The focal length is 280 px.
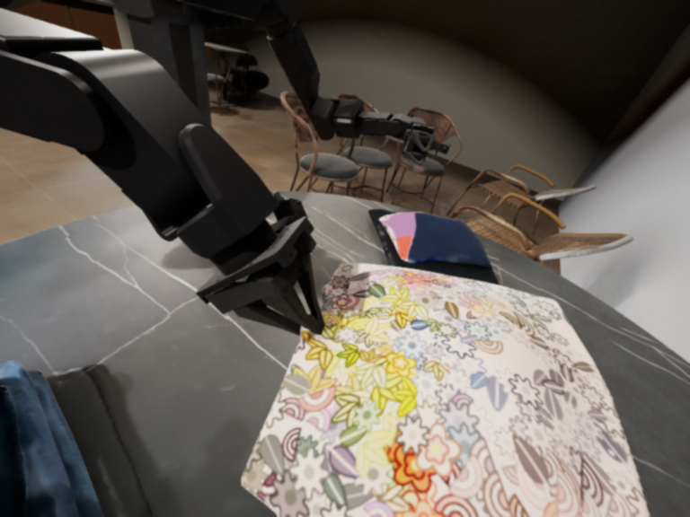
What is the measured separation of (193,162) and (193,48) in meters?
0.713

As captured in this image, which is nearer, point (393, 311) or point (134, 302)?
point (393, 311)

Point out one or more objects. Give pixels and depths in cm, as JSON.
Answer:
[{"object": "blue folded jeans", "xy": [57, 469], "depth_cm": 22.2}]

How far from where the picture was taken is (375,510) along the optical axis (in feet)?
0.573

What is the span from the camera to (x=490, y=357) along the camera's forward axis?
24.2 centimetres

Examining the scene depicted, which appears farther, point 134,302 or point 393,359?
point 134,302

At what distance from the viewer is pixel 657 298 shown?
1118 mm

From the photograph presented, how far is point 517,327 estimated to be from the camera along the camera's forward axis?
0.278 meters

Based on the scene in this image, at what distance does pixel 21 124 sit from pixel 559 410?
0.420 m

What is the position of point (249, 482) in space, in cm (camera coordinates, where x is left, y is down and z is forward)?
(6.3, 14.8, 18.6)

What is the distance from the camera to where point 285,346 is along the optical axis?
1.304 ft

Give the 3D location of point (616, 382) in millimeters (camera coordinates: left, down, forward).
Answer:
(-447, 204, 463)

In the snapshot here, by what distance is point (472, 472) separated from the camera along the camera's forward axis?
7.15 inches

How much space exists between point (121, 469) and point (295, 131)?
6.040 ft

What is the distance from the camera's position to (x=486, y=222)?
1.914 meters

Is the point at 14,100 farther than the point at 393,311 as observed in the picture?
No

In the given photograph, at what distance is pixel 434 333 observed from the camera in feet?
0.856

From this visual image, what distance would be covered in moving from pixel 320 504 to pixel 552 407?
186mm
